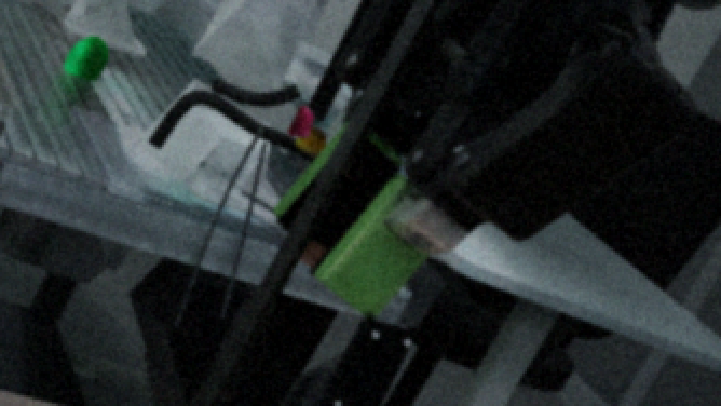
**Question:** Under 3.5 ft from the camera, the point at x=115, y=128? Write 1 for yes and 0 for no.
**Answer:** 0

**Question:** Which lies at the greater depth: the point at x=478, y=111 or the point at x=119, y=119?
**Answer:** That's the point at x=119, y=119.

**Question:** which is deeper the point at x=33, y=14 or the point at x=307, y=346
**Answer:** The point at x=33, y=14, I'd say.

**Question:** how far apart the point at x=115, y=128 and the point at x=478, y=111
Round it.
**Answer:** It's about 4 ft.

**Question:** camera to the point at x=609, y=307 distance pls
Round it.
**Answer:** The camera is 6 ft from the point at x=609, y=307.

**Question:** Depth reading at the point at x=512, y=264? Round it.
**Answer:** 6 ft.

